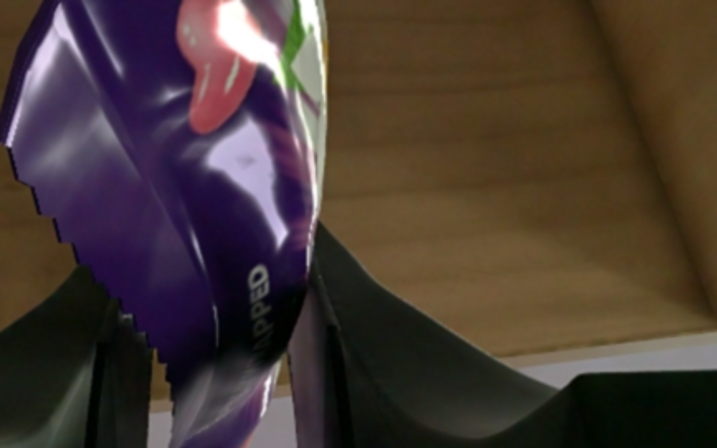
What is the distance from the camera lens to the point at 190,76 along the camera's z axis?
3.32 inches

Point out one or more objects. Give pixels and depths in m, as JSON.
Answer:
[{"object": "purple candy bag", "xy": [189, 185], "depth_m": 0.092}]

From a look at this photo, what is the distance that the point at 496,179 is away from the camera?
0.24 meters

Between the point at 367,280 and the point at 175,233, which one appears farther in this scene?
the point at 367,280

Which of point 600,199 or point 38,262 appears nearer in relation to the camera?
point 38,262

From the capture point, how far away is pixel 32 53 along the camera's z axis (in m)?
0.06

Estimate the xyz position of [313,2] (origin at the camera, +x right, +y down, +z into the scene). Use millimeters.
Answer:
(-5, -24, 108)

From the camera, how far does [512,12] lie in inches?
10.77

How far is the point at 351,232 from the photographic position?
0.23 meters

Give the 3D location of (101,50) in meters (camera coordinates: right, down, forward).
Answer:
(-0.019, -0.013, 0.073)

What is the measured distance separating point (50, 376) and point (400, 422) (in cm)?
3.3

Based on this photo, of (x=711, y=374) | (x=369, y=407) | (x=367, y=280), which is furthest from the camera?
(x=367, y=280)

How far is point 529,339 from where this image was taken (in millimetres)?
223

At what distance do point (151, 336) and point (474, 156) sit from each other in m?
0.17

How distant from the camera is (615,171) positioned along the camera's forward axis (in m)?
0.25

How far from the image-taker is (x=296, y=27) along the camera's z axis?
102 millimetres

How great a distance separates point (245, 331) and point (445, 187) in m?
0.14
